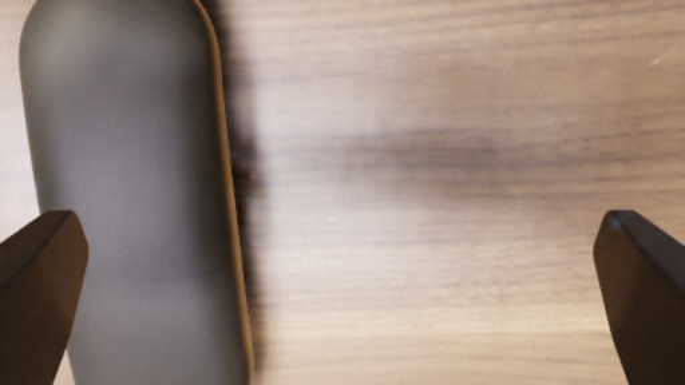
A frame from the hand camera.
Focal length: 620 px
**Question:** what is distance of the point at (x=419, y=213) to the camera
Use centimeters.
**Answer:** ~23.3 centimeters

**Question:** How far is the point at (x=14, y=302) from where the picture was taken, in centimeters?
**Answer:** ~8.3 centimeters

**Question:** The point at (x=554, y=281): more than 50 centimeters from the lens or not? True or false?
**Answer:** false

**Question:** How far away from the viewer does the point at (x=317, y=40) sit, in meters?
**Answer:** ~0.221 meters

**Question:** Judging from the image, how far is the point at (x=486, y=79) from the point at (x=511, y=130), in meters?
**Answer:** ~0.021 meters

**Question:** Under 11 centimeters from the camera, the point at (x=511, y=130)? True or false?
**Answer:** false

